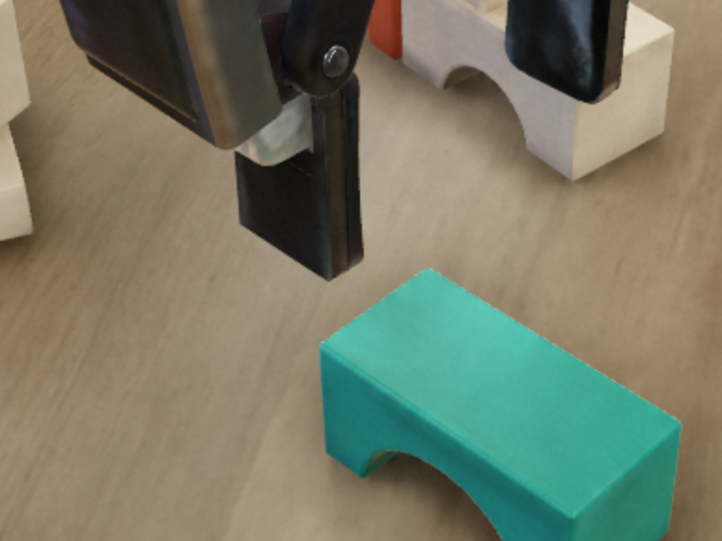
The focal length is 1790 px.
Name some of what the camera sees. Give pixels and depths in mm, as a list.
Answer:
- green arch block (575, 489): 295 mm

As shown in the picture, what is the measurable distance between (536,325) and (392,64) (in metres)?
0.098

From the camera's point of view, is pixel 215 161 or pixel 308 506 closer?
pixel 308 506

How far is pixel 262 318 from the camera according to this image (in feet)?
1.216

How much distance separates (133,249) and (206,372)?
0.140ft

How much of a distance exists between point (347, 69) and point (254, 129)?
0.073 ft

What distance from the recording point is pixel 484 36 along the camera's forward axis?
0.402m

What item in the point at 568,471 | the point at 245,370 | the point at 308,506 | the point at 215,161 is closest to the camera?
the point at 568,471

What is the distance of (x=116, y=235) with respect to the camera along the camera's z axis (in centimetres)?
39.2

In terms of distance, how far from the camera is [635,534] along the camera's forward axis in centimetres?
31.3

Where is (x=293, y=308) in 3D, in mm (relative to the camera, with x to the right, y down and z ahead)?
(-14, 8, 373)

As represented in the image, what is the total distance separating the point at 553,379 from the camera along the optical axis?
0.314 m

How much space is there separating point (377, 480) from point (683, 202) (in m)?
0.105

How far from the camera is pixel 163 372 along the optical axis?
360mm

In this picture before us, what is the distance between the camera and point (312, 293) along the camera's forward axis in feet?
1.233

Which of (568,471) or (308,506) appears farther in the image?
(308,506)

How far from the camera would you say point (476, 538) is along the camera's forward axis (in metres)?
0.325

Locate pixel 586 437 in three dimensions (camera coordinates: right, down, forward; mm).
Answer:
(38, 28, 303)
